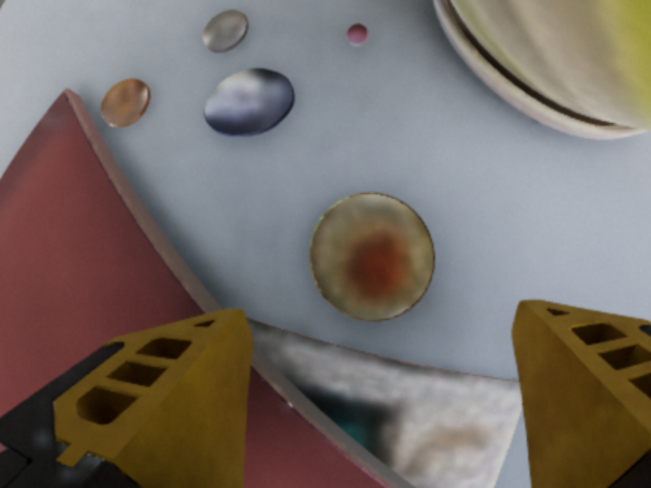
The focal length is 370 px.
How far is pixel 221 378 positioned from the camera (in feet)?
0.265

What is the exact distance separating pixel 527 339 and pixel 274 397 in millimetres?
83

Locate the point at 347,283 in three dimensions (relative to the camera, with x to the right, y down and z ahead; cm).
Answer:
(0.8, 1.4, 13.2)

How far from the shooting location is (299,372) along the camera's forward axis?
5.27 inches

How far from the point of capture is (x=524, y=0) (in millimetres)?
61

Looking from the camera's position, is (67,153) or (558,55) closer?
(558,55)

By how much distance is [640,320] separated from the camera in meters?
0.061

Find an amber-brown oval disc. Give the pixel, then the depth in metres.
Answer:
(121, 109), 0.149 metres

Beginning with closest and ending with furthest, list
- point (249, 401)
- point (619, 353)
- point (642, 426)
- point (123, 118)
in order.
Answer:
point (642, 426) → point (619, 353) → point (249, 401) → point (123, 118)

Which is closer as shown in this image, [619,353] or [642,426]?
[642,426]

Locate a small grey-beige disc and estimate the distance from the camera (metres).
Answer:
(236, 25), 0.144 metres

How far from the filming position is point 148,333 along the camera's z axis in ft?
0.264

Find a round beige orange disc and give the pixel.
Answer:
(355, 250)

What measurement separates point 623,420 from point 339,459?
99mm

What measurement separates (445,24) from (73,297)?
0.625 feet

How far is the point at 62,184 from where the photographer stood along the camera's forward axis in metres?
0.136

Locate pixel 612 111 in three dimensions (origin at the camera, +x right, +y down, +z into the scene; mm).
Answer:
(81, -36, 77)

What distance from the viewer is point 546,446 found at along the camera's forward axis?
2.57 inches

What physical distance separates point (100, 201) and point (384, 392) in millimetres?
133

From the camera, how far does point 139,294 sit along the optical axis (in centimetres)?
12.8
